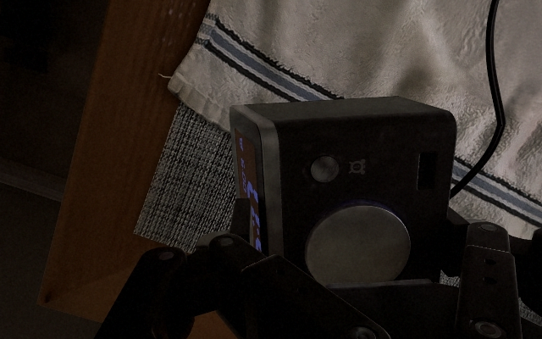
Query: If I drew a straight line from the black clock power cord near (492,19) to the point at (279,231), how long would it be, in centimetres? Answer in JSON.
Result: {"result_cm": 12.2}
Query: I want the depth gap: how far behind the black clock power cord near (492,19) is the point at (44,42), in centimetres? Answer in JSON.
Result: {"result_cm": 58.0}
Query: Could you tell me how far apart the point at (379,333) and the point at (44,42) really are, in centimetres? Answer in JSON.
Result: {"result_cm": 86.5}
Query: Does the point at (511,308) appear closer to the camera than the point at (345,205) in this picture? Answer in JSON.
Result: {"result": true}
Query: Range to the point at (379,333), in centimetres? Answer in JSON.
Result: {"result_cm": 7.1}
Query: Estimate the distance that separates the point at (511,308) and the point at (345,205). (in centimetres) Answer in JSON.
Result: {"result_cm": 5.9}
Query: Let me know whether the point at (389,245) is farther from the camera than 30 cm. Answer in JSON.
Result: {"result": false}
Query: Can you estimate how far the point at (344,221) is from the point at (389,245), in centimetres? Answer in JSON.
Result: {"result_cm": 2.0}
